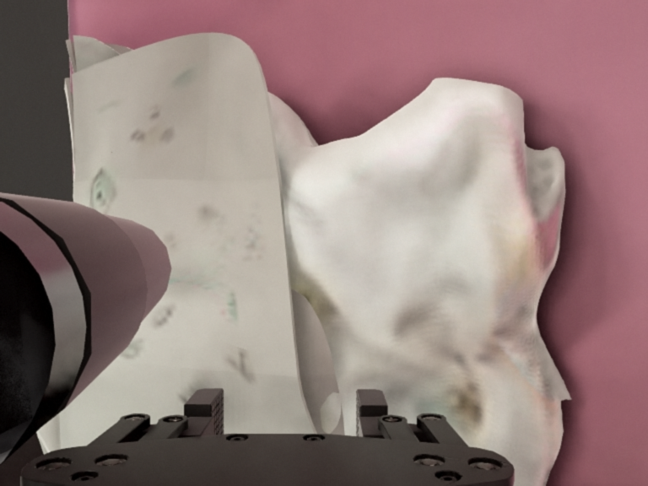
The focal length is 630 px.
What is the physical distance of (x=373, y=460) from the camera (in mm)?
119

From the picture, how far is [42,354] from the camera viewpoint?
0.77 inches

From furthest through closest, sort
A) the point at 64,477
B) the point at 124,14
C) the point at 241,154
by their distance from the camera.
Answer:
the point at 124,14, the point at 241,154, the point at 64,477

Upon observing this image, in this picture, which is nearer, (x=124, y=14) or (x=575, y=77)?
(x=575, y=77)

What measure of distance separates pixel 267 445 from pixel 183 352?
90 mm

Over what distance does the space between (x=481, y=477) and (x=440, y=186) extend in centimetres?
10.4

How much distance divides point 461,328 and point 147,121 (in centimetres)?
13.0

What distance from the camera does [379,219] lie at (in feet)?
0.66

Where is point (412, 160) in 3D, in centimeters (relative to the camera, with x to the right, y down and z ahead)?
(2.7, -2.5, 19.2)

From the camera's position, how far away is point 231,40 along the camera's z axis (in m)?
0.22

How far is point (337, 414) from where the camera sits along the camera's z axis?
206 millimetres

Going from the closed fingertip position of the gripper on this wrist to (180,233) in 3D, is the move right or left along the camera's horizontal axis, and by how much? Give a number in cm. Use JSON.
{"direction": "left", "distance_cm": 3.9}

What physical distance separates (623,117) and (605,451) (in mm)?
107

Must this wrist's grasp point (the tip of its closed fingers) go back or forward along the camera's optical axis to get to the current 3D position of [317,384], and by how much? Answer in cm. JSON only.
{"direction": "forward", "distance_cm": 2.0}

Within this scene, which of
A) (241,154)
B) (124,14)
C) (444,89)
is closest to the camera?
(444,89)

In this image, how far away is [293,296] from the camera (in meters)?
0.21

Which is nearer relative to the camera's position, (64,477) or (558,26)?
(64,477)

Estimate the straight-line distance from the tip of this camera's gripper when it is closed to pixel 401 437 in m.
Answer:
0.05

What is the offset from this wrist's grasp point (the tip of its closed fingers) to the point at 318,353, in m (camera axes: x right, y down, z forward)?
(0.008, -0.017, 0.020)

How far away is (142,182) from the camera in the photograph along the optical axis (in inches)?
8.78

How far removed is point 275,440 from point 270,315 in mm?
75

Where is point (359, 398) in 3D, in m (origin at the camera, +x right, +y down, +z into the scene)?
(0.010, 0.044, 0.178)

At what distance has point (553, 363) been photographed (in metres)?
0.20

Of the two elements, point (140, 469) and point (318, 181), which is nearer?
point (140, 469)

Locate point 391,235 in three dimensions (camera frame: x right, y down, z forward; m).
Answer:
(0.022, -0.002, 0.201)

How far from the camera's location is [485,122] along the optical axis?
194 millimetres

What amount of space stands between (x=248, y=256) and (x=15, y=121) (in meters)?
1.35
